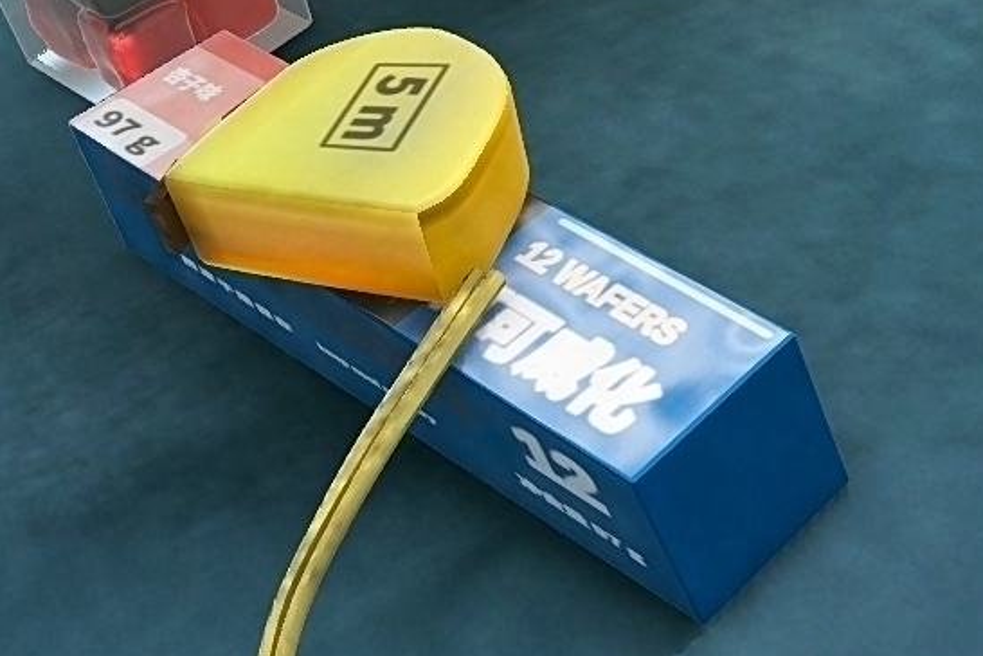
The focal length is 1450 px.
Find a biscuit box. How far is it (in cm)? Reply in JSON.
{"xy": [650, 431], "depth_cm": 29.4}
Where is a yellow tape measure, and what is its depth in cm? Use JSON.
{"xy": [314, 197], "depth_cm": 31.7}
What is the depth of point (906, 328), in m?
0.365
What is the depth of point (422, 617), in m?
0.325
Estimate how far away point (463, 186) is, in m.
0.314
